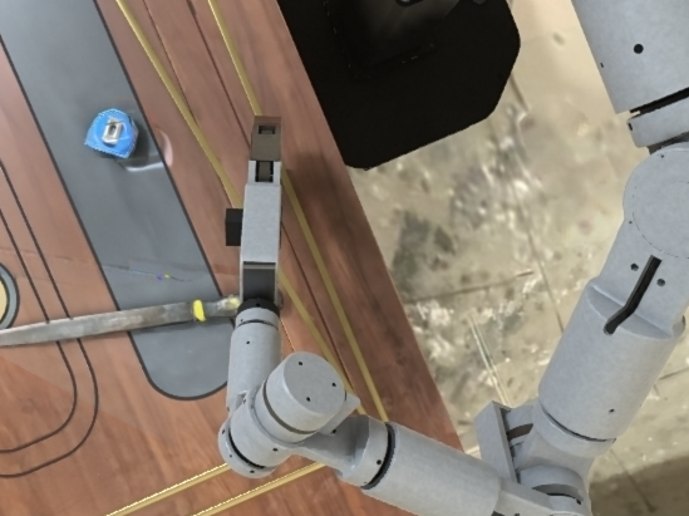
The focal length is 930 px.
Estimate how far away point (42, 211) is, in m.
1.234
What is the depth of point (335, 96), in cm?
188.9
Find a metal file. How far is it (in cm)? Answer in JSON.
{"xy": [158, 313], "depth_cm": 123.4}
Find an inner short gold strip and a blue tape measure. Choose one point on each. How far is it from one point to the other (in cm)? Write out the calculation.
Inner short gold strip: pixel (180, 489), depth ≈ 125.8 cm
Blue tape measure: pixel (113, 128), depth ≈ 119.8 cm
Difference across the image ≈ 48.6 cm
Depth difference = 125.8 - 119.8 = 6.0 cm
Total distance = √(difference across the image² + depth difference²) = √(48.6² + 6.0²) = 49.0 cm
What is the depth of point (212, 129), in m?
1.236
